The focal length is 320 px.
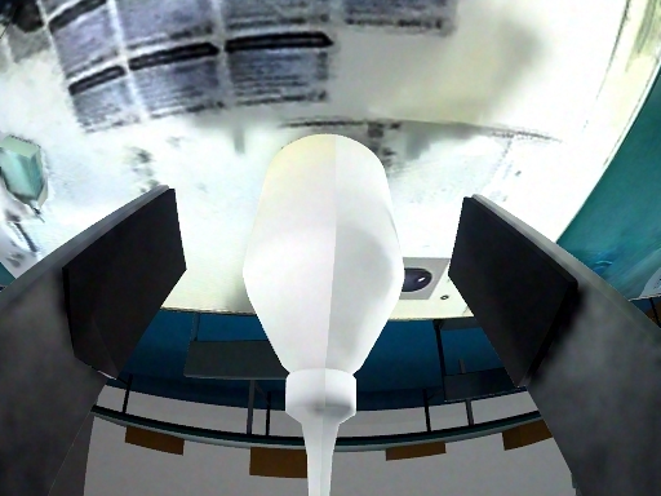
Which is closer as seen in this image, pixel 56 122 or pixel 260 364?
pixel 56 122

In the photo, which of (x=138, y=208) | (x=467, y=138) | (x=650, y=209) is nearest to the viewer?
(x=138, y=208)

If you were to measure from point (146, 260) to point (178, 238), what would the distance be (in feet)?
0.070

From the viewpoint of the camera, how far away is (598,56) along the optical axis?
4.49 inches

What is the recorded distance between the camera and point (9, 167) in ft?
0.476

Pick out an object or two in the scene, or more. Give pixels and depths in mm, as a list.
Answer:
- small pale green box (21,178): 155 mm
- white squeeze bottle (336,238): 116 mm
- chair (222,357): 679 mm

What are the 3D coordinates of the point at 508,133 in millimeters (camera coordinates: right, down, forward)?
(109, -70, 166)

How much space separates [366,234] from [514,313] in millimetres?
67

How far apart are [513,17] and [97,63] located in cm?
22.0

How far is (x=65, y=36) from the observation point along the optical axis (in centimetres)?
10.3

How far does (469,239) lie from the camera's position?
0.088 metres

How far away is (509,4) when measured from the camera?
106 mm

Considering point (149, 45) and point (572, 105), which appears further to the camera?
point (572, 105)

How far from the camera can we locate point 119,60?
12.2 cm

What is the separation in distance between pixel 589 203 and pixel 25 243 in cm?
56.5

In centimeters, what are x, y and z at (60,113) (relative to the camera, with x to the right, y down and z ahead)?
(-17.4, -8.7, 13.9)

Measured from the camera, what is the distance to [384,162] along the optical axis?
0.186 m

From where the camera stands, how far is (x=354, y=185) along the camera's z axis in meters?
0.138
